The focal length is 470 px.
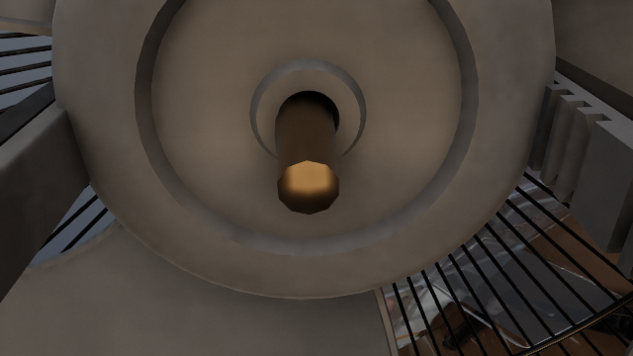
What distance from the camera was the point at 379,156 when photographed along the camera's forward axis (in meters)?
0.068

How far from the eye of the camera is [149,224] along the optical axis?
69mm

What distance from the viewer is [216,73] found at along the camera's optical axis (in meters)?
0.061

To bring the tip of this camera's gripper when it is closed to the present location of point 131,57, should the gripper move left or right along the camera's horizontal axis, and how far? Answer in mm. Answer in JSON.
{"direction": "left", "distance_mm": 21}

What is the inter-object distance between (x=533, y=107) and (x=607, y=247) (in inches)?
0.82

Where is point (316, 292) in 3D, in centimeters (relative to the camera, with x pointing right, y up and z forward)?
(0.0, -1.9, 7.7)

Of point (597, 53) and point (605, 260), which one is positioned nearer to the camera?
point (597, 53)

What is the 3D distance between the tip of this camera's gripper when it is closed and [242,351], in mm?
69

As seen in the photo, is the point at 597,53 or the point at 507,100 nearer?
the point at 507,100

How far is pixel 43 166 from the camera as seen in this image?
0.179 feet

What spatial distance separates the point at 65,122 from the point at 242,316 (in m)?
0.066

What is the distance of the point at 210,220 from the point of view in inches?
2.78

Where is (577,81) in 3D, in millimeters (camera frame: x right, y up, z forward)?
(35, 13, 63)

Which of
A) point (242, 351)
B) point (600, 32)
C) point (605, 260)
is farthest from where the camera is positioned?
point (605, 260)

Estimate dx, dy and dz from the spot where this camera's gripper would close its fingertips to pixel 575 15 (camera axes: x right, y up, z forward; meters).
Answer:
(0.046, 0.015, 0.004)

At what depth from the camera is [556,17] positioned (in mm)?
81

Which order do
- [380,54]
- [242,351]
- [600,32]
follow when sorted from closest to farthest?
[380,54], [600,32], [242,351]

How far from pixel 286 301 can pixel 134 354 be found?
0.150ft

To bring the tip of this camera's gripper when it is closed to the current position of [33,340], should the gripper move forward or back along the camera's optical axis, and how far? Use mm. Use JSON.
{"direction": "forward", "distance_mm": 44}

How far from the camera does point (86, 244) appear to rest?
0.106 meters

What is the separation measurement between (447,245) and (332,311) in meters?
0.040

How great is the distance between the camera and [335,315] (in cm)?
10.4

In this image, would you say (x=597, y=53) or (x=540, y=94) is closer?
(x=540, y=94)

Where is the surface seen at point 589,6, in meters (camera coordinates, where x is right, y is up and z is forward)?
(0.047, 0.029, 0.080)

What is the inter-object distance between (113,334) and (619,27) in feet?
0.422

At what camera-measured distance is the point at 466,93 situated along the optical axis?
0.063 metres
